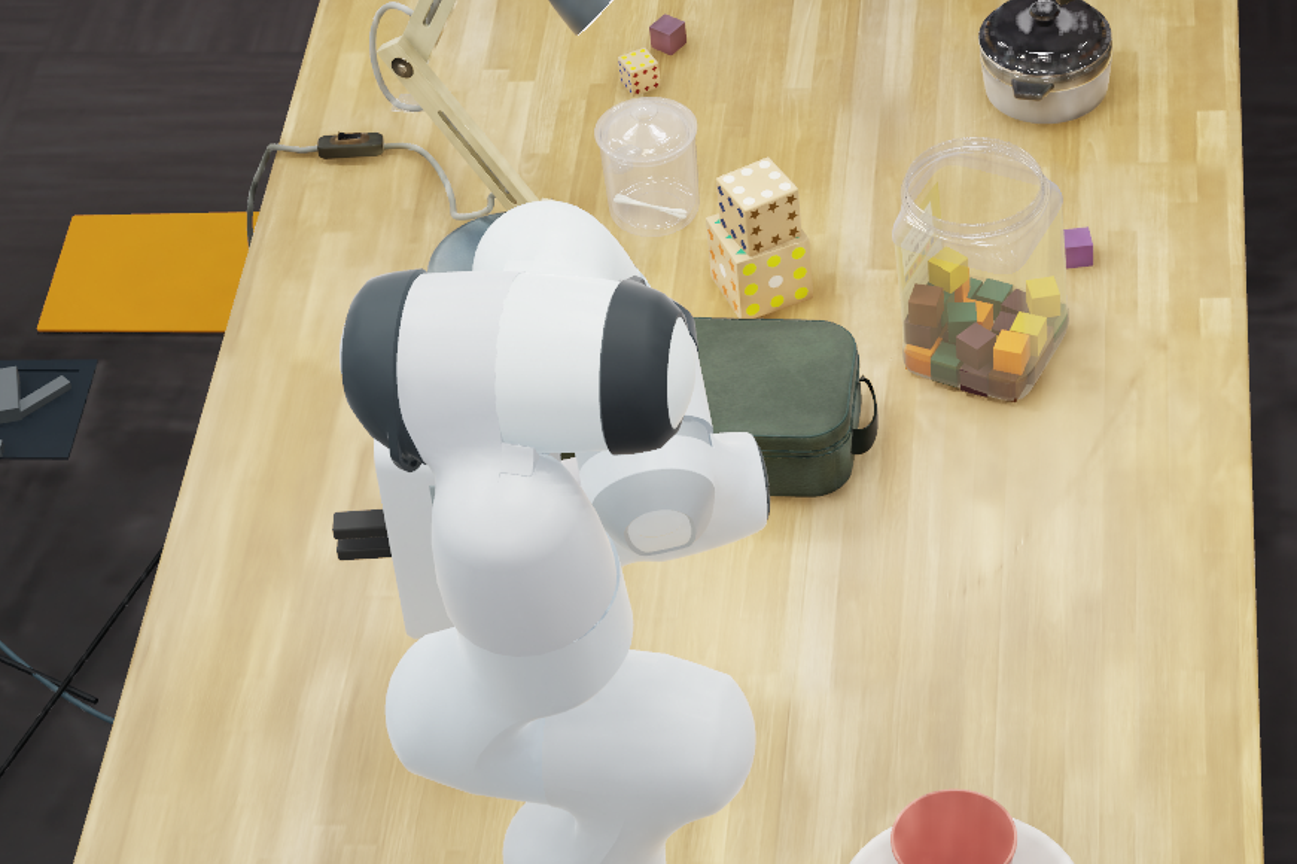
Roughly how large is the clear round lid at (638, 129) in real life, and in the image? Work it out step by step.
Physical size ≈ 9.3 cm
Edges: (594, 129), (696, 129)
Size in pixels = 696 - 594 = 102 px
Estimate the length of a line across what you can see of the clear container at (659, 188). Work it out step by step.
Physical size ≈ 8.3 cm
Edges: (607, 195), (698, 184)
Size in pixels = sqrt((698 - 607)^2 + (195 - 184)^2) = 92 px
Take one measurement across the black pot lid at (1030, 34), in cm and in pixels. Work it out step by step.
Physical size ≈ 12.5 cm
Edges: (978, 34), (1112, 34)
Size in pixels = 1112 - 978 = 134 px
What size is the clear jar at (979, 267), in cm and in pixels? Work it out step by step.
Physical size ≈ 22.0 cm
Edges: (973, 137), (986, 393)
Size in pixels = sqrt((986 - 973)^2 + (393 - 137)^2) = 256 px
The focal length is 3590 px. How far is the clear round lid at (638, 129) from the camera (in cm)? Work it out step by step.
Depth = focal length * physical size / size in pixels = 3590 * 9.3 / 102 = 327.3 cm
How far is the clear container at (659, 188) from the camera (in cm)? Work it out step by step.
Depth = focal length * physical size / size in pixels = 3590 * 8.3 / 92 = 323.9 cm
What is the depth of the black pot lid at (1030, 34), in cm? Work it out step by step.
Depth = focal length * physical size / size in pixels = 3590 * 12.5 / 134 = 334.9 cm
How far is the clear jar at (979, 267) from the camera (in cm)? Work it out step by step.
Depth = focal length * physical size / size in pixels = 3590 * 22.0 / 256 = 308.5 cm
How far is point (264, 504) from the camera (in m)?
3.055
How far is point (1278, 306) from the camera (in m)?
4.263
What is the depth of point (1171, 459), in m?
3.025
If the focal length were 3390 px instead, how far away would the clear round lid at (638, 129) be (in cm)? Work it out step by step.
Depth = focal length * physical size / size in pixels = 3390 * 9.3 / 102 = 309.1 cm
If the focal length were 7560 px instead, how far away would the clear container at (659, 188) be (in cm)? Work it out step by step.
Depth = focal length * physical size / size in pixels = 7560 * 8.3 / 92 = 682.0 cm
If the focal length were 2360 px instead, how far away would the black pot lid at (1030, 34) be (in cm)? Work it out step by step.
Depth = focal length * physical size / size in pixels = 2360 * 12.5 / 134 = 220.1 cm
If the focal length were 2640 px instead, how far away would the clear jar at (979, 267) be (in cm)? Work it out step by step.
Depth = focal length * physical size / size in pixels = 2640 * 22.0 / 256 = 226.9 cm
